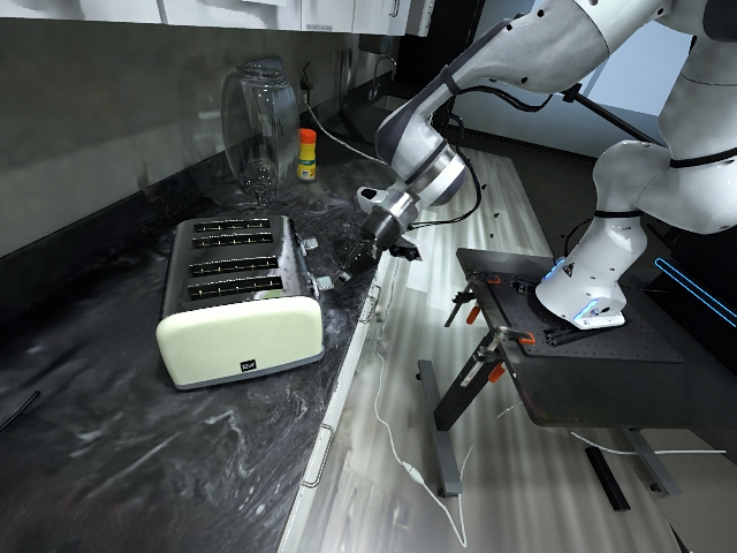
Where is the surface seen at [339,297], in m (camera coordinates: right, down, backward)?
(-0.070, 0.051, -0.694)

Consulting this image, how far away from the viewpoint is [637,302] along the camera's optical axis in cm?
94.3

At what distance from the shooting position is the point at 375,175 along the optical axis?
1274mm

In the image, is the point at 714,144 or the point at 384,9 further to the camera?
the point at 384,9

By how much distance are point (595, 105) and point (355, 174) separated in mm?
851

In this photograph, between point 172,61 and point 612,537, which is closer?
point 172,61

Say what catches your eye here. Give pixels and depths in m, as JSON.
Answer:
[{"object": "cabinet door", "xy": [375, 17], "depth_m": 1.135}, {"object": "clear container", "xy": [256, 119], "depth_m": 0.770}, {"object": "toaster", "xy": [213, 272], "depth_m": 0.478}]

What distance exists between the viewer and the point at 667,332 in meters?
0.852

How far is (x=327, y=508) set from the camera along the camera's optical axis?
1048mm

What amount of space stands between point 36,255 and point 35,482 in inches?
15.66

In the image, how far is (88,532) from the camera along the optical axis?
346 mm

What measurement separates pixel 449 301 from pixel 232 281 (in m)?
1.706

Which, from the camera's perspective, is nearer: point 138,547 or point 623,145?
point 138,547

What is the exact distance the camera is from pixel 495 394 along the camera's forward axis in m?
1.493

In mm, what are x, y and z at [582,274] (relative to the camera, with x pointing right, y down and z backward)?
(496, -4, -678)

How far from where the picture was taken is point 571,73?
1.245 feet

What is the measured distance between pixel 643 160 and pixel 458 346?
4.248 ft

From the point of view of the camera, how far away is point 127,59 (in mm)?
610
